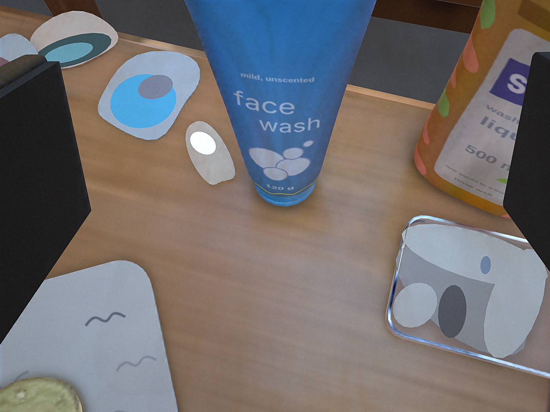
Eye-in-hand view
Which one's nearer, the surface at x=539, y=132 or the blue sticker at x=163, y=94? surface at x=539, y=132
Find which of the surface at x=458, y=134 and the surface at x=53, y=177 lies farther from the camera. surface at x=458, y=134
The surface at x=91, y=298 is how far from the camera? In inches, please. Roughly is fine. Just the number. 12
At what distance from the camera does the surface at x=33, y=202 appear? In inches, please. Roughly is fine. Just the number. 3
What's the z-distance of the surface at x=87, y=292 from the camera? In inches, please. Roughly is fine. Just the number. 12
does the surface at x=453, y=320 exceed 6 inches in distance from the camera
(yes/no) Yes
